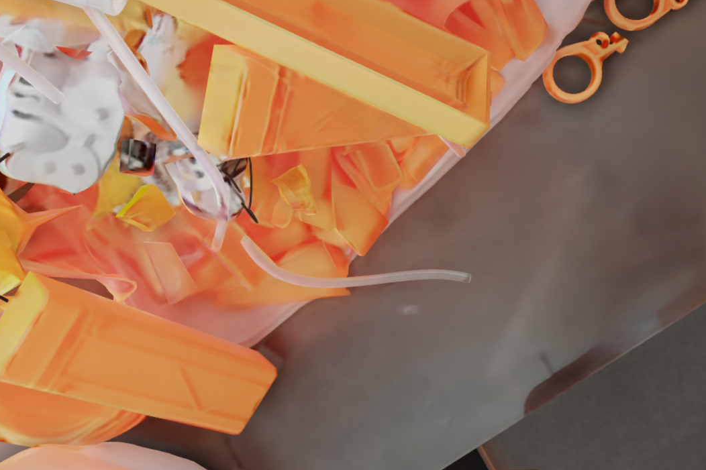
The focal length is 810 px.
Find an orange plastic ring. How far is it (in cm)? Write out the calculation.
Pixel: (664, 1)
Opposite edges: (603, 1), (687, 1)
Size in pixels = 687 - 603 = 84 px
Actual size ≈ 3.4 cm
Depth = focal length * actual size / size in pixels = 810 * 3.4 / 84 = 32.8 cm
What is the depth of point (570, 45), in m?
0.338
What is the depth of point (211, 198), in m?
0.274
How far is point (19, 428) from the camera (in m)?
0.291
